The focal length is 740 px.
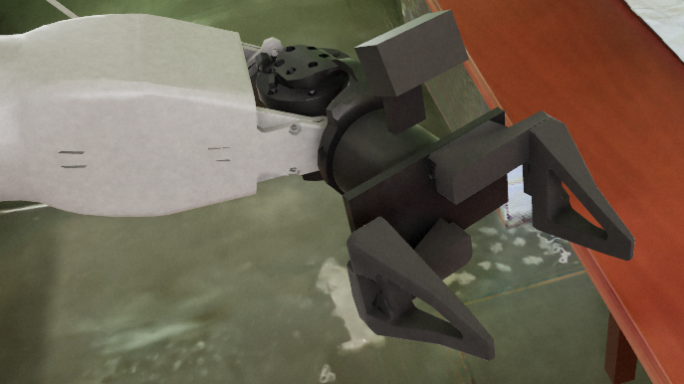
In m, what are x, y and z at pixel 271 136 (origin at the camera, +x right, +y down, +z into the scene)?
(-0.039, -0.031, 0.436)

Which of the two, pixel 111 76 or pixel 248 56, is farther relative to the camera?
pixel 248 56

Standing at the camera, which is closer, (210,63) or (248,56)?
(210,63)

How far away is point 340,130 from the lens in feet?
1.380

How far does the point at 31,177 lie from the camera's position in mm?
428

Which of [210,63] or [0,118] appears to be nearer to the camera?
[0,118]

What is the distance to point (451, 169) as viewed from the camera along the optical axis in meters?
0.365

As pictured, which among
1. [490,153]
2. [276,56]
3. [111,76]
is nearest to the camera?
[490,153]

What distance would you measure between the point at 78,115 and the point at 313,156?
12.7 cm

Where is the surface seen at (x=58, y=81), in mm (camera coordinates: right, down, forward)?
(-142, -56, 404)

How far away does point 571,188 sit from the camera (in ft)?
1.194

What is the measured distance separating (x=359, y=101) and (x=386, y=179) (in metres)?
0.069

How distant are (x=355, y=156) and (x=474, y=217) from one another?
7.8 centimetres

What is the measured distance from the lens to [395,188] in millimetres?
374

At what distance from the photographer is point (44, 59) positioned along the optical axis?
0.419m

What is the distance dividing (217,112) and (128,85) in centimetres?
4.6

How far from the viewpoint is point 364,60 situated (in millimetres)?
340

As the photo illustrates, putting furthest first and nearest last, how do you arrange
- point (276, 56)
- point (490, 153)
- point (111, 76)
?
point (276, 56), point (111, 76), point (490, 153)

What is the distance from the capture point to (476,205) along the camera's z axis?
0.418m

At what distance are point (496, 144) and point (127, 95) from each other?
0.192m

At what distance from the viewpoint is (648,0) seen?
2.561 feet

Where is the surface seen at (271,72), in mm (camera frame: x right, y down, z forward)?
(-43, -75, 478)

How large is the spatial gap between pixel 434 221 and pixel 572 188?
79 millimetres
